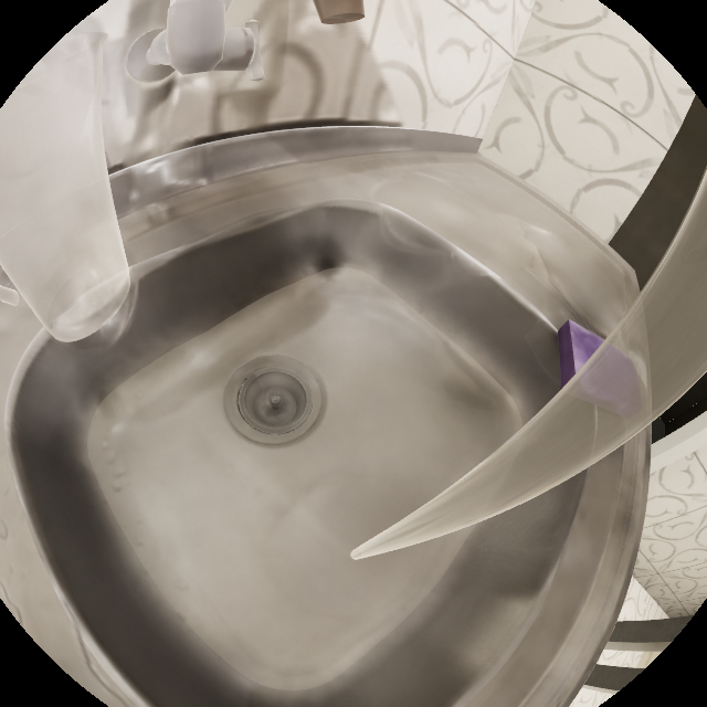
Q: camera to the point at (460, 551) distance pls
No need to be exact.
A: 19 cm.
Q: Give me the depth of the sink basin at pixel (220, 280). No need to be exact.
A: 26 cm.
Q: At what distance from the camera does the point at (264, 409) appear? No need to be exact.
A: 28 cm.
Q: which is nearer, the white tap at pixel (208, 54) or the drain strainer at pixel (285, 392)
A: The white tap.
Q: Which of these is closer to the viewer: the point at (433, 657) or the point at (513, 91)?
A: The point at (433, 657).
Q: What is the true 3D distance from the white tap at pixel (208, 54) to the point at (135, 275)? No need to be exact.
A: 18 cm.
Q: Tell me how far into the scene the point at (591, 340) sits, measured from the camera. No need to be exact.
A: 21 cm.
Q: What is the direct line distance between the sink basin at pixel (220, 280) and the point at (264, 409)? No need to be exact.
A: 13 cm.
